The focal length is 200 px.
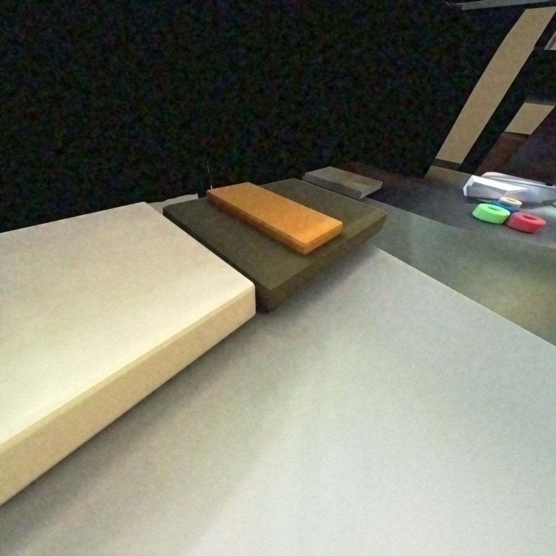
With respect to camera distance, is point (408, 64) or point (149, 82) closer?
point (408, 64)

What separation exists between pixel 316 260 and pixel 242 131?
82.3 centimetres

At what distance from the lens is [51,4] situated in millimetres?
343

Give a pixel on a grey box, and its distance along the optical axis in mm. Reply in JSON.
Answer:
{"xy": [336, 178], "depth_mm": 347}

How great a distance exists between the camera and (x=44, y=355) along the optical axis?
76 mm

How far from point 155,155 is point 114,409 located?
971 mm

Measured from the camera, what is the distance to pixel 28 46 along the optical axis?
0.455 metres

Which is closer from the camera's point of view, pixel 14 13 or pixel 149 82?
pixel 14 13

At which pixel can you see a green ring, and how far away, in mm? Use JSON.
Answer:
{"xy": [495, 217], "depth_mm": 279}

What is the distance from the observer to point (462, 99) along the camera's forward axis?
0.351 m

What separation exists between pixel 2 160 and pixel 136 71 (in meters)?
0.462

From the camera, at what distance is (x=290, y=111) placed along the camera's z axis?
23.70 inches

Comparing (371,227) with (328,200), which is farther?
(328,200)

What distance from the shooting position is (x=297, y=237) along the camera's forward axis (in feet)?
0.451

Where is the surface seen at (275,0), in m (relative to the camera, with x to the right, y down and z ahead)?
(-0.004, -0.335, 0.239)

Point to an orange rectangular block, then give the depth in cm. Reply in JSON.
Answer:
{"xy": [268, 211], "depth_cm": 16.5}

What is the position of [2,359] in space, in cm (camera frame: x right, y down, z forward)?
(-10.4, 3.1, 7.5)

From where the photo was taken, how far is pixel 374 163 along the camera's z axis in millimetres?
488

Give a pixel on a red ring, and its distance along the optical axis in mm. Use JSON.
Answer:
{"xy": [525, 225], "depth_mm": 266}

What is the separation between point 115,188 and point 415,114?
949 mm

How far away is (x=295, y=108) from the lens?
59.6 centimetres
